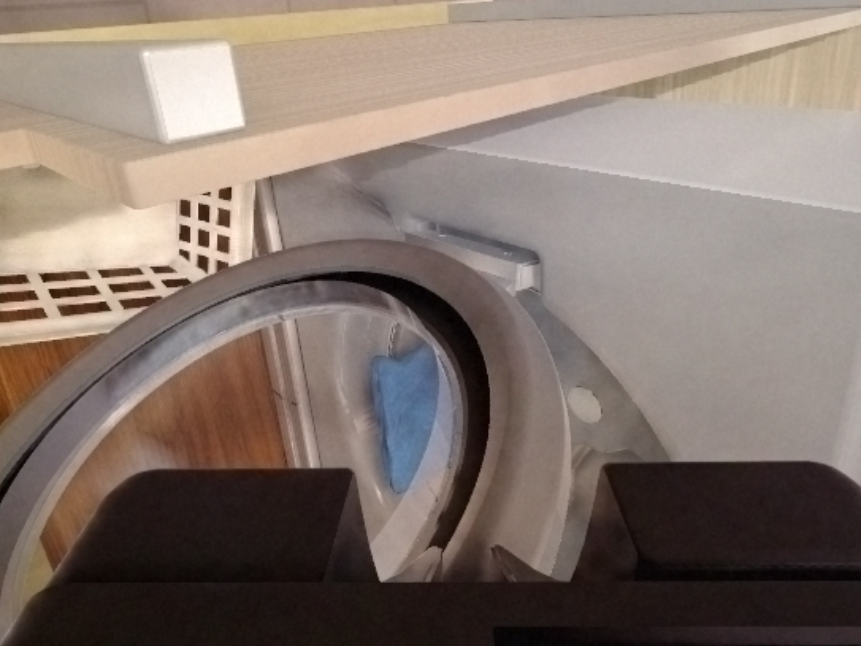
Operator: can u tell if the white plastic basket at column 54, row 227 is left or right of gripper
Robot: left
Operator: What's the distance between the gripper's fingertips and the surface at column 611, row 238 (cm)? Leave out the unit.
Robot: 13.1
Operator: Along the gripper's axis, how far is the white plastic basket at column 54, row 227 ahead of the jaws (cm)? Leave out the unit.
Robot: 22.8
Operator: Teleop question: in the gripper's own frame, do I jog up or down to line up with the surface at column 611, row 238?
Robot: up
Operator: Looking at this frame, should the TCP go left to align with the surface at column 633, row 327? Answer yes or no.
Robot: no
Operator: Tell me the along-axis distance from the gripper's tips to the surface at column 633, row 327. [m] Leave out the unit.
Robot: 0.102
